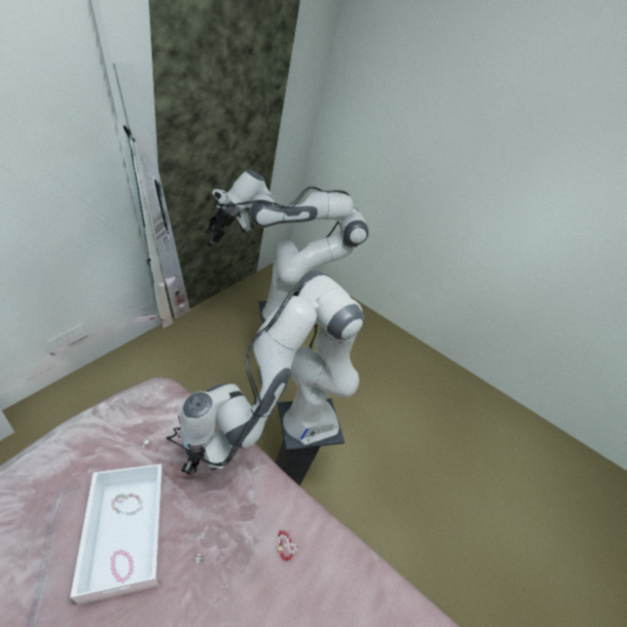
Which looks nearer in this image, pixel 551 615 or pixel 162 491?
pixel 162 491

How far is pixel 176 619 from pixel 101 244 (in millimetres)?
1452

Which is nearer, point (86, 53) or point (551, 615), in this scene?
point (86, 53)

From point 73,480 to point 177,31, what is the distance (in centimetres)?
164.1

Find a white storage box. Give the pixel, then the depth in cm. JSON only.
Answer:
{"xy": [96, 539], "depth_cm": 99.3}

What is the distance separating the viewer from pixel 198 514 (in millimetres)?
1094

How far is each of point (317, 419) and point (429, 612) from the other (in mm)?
647

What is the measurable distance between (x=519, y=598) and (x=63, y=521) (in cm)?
190.1

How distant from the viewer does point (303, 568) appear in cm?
105.2

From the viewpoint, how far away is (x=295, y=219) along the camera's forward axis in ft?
4.507

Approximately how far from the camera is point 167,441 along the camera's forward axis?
121.9 cm

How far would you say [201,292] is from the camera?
96.18 inches

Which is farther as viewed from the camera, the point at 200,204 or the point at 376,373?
the point at 376,373

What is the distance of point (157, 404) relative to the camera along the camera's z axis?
51.99 inches

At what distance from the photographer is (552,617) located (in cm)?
159.7

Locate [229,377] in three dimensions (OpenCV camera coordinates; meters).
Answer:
(-0.498, 0.382, 2.112)

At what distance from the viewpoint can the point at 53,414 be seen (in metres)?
1.723

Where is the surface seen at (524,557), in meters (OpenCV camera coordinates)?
(1.045, 1.210, 1.759)
